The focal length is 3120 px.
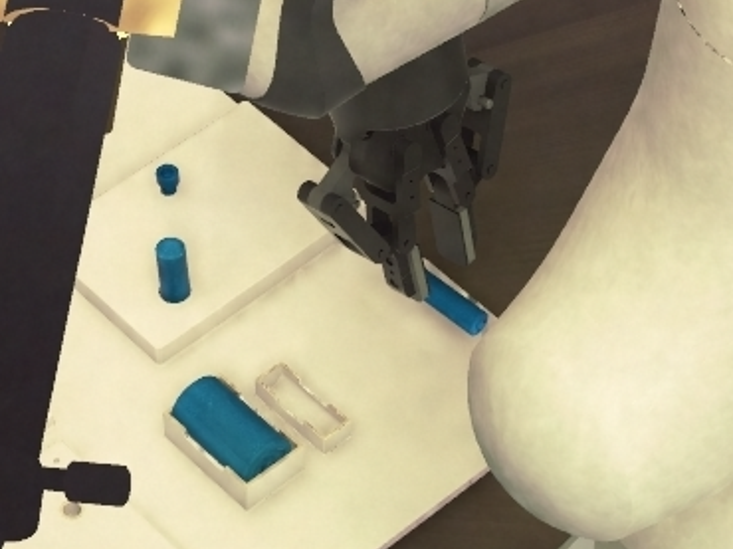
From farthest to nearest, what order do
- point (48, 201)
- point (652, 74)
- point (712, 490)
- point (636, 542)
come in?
point (636, 542), point (712, 490), point (652, 74), point (48, 201)

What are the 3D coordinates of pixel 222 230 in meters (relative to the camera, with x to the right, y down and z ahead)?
(-0.078, -0.024, 1.691)

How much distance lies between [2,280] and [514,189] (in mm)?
747

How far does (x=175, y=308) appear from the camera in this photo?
1.657m

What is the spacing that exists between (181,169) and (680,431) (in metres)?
0.610

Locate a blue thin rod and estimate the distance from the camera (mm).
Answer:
[464,310], 1651 mm

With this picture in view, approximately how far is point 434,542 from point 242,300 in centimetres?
18.0

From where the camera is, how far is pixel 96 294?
166.5cm

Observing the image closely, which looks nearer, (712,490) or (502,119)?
(712,490)

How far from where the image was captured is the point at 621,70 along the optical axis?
5.875ft

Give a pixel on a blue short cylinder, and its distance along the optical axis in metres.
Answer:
(173, 266), 1.638 metres

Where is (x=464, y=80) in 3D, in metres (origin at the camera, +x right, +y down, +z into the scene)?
(0.048, -0.096, 1.541)

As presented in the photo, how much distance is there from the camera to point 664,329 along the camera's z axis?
1.148 meters

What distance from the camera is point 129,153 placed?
174.8 centimetres

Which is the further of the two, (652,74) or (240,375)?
(240,375)

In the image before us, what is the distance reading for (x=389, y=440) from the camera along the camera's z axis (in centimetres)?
161.4

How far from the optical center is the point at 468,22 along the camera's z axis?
138.6cm

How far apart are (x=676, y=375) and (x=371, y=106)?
1.322ft

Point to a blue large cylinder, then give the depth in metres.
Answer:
[203,421], 1.589 metres

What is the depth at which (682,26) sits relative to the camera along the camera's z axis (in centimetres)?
107.7
